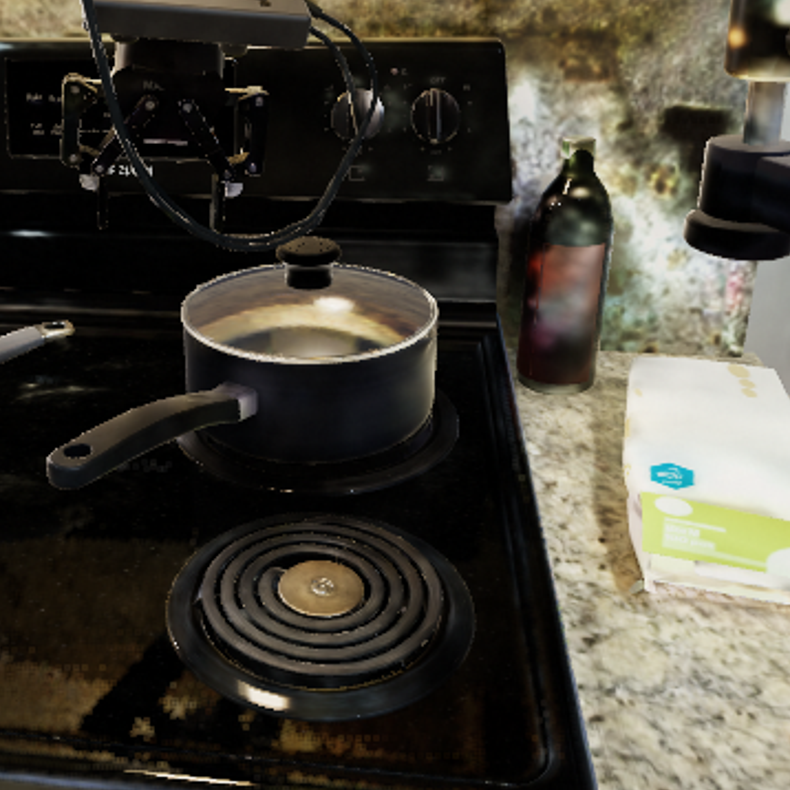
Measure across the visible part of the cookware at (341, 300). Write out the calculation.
True size ≈ 20.1 cm
Edge pixels: (185, 300), (432, 300)
Apparent size = 432 - 185 = 247 px
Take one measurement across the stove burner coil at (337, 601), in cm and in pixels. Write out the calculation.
True size ≈ 14.5 cm
Edge pixels: (213, 560), (432, 633)
Apparent size = √((432 - 213)² + (633 - 560)²) = 231 px
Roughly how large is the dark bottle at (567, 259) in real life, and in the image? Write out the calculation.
True size ≈ 24.2 cm
Edge pixels: (554, 394), (579, 150)
Apparent size = √((579 - 554)² + (394 - 150)²) = 245 px
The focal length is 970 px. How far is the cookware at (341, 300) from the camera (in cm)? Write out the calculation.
Distance from the camera = focal length · true size / apparent size = 970 · 20.1 / 247 = 78.9 cm
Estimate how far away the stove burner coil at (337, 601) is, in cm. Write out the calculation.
Distance from the camera = focal length · true size / apparent size = 970 · 14.5 / 231 = 60.9 cm
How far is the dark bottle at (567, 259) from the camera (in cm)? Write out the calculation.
Distance from the camera = focal length · true size / apparent size = 970 · 24.2 / 245 = 95.8 cm
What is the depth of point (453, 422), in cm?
80.8
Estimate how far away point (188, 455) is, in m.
0.772
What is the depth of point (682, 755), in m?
0.555
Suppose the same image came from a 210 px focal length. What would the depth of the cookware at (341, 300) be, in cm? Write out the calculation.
Distance from the camera = focal length · true size / apparent size = 210 · 20.1 / 247 = 17.1 cm
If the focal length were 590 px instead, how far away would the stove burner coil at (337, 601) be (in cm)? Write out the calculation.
Distance from the camera = focal length · true size / apparent size = 590 · 14.5 / 231 = 37.0 cm
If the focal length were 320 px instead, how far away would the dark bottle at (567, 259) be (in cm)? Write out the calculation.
Distance from the camera = focal length · true size / apparent size = 320 · 24.2 / 245 = 31.6 cm
